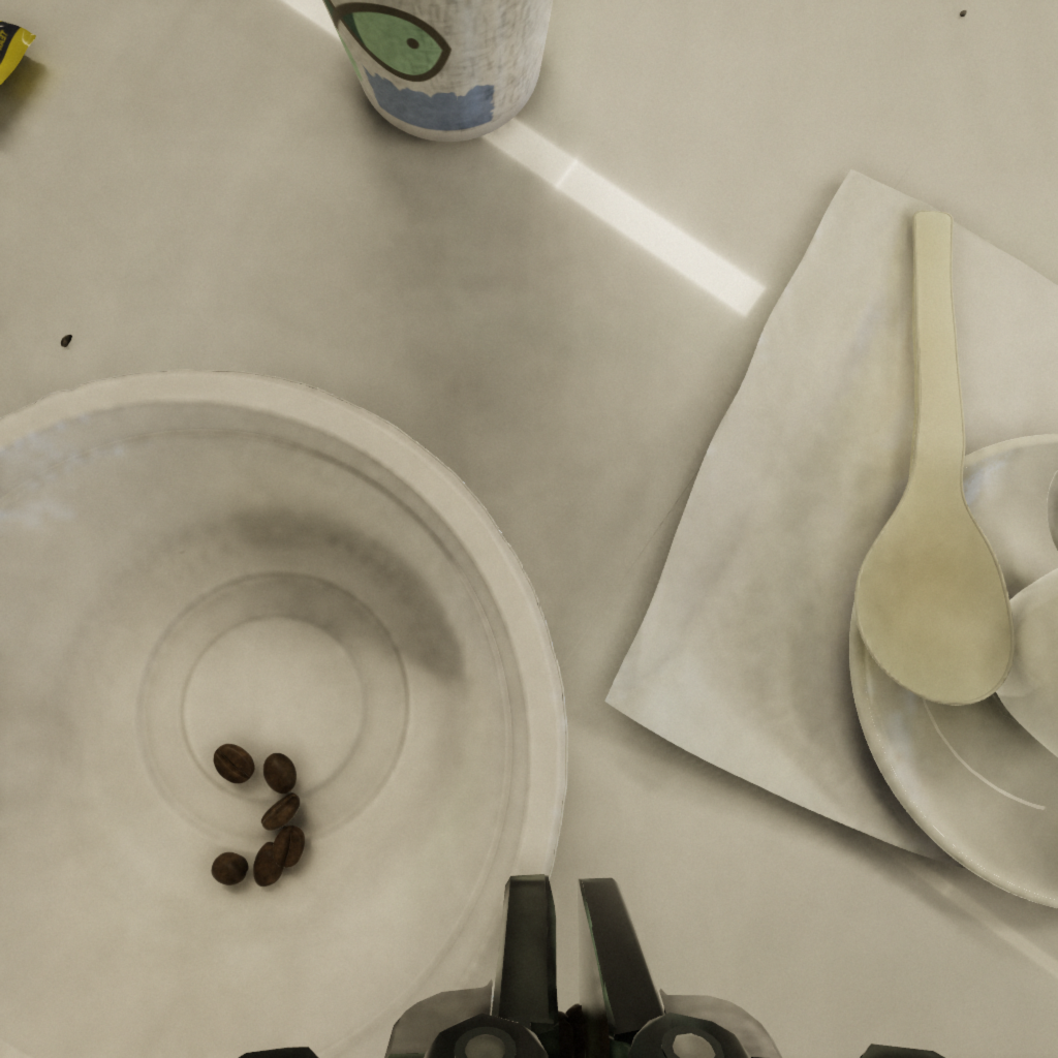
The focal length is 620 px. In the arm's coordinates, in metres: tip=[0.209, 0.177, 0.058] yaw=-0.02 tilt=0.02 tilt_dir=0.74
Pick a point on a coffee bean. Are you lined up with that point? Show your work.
Coffee bean: at (229, 766)
Going straight down, the gripper lands at: (546, 798)
Gap right in the image ≈ -0.084 m
Gap up in the image ≈ 0.011 m
Image right, in the arm's axes = (cos(yaw), sin(yaw)) = (cos(-0.02), sin(-0.02)) = (1.000, -0.020)
Image up, in the arm's axes = (-sin(yaw), cos(yaw)) = (0.020, 1.000)
Move = gap right · image right + gap up · image up = -0.084 · (1.000, -0.020) + 0.011 · (0.020, 1.000) = (-0.084, 0.013) m
Goal = tip + move = (0.209, 0.177) + (-0.084, 0.013) = (0.125, 0.190) m
Distance to move = √((-0.084)² + 0.013²) = 0.085 m
Lined up (within 0.02 m)? 0.085 ≥ 0.02, so no
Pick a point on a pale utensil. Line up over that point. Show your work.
Pale utensil: at (958, 642)
Going straight down, the gripper lands at: (546, 798)
Gap right in the image ≈ 0.100 m
Gap up in the image ≈ 0.045 m
Image right, in the arm's axes = (cos(yaw), sin(yaw)) = (cos(-0.02), sin(-0.02)) = (1.000, -0.020)
Image up, in the arm's axes = (-sin(yaw), cos(yaw)) = (0.020, 1.000)
Move = gap right · image right + gap up · image up = 0.100 · (1.000, -0.020) + 0.045 · (0.020, 1.000) = (0.101, 0.043) m
Goal = tip + move = (0.209, 0.177) + (0.101, 0.043) = (0.310, 0.220) m
Distance to move = √(0.101² + 0.043²) = 0.110 m
Already lined up (within 0.02 m)? 0.110 ≥ 0.02, so no
